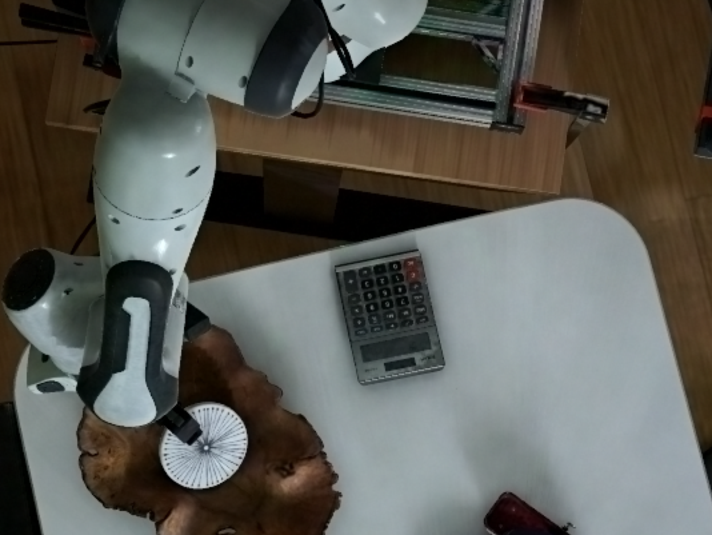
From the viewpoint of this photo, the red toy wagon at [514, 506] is 2.48 m away.
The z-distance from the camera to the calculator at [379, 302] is 2.52 m.
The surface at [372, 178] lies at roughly 3.30 m from the camera.
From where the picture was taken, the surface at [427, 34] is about 2.57 m away.
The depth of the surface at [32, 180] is 3.28 m.
